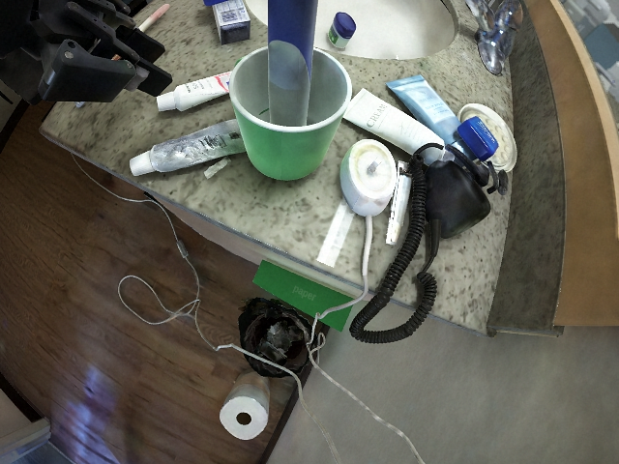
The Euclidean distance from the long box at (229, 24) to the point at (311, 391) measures 88.7 centimeters.
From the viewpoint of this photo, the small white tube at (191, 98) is 22.0 centimeters away.
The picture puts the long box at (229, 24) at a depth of 23.2 centimeters.
